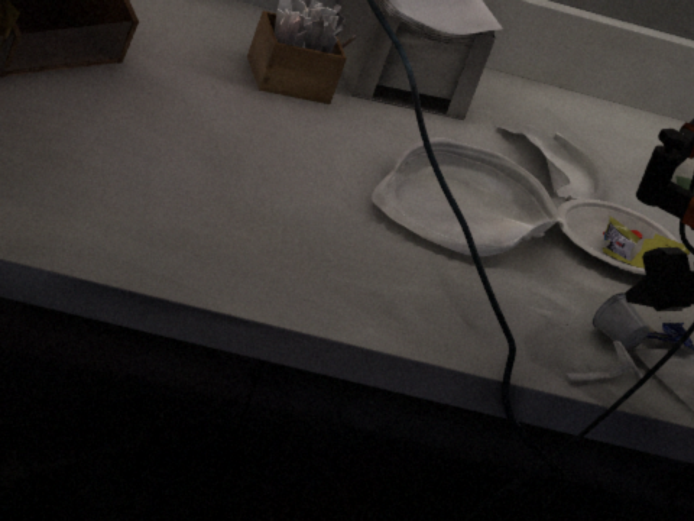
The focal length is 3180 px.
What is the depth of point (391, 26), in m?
3.588
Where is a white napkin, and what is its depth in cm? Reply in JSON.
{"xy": [687, 371], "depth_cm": 331.9}
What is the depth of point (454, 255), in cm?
337.4
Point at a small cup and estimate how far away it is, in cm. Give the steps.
Location: (618, 327)
Edges: (604, 302), (636, 346)
Span in the image = sqrt((636 - 604)^2 + (346 - 302)^2) = 54 px
Real span ≈ 5.7 cm
Depth = focal length * real span / span in the image = 3180 * 5.7 / 54 = 335.7 cm
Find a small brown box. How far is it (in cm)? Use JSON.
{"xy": [278, 64], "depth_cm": 354.5}
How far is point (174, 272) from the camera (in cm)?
313.7
